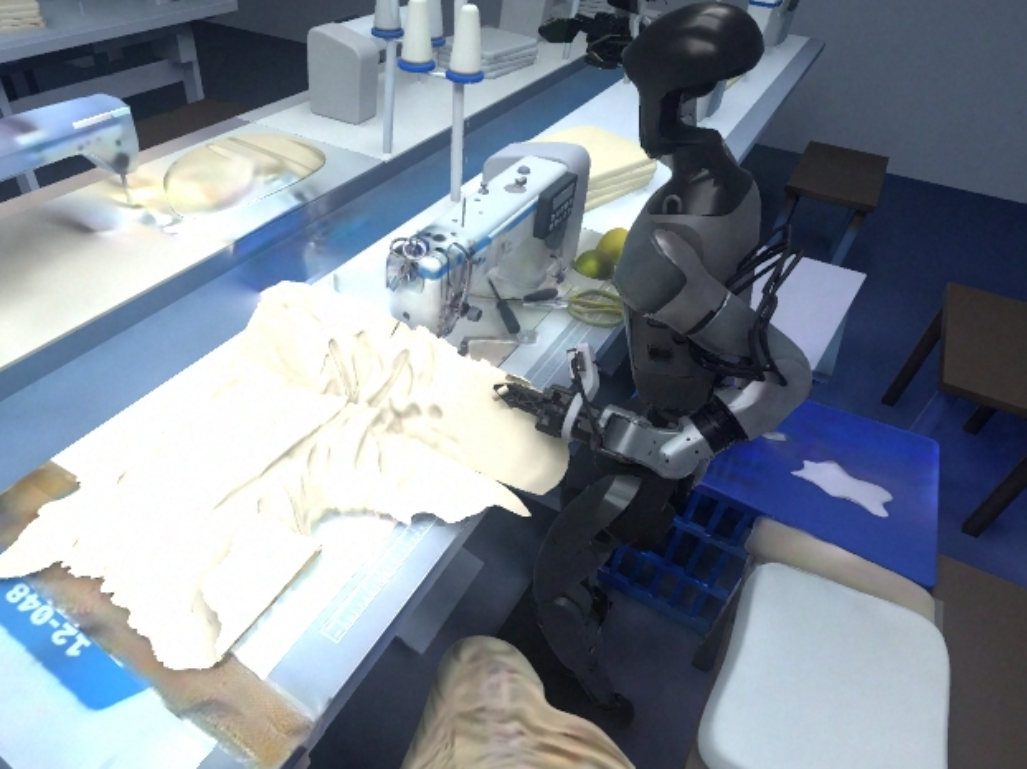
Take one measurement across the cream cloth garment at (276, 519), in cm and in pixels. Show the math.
Actual size ≈ 51.1 cm
Opposite edges: (150, 641), (455, 348)
Size in the image = √((455 - 150)² + (641 - 348)²) = 423 px
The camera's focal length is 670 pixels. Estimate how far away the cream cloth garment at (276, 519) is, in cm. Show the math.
Distance = focal length · actual size / size in the image = 670 · 51.1 / 423 = 80.9 cm
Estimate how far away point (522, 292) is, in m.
1.263
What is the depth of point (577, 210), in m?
1.248
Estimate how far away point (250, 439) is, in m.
0.820
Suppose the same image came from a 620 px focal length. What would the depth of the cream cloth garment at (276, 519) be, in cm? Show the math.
Distance = focal length · actual size / size in the image = 620 · 51.1 / 423 = 74.9 cm
